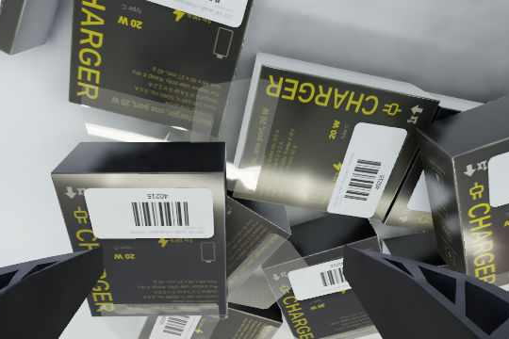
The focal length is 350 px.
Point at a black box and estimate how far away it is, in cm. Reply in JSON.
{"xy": [291, 161], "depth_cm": 18.4}
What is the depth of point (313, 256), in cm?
21.6
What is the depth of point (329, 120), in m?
0.17
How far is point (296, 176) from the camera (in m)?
0.19
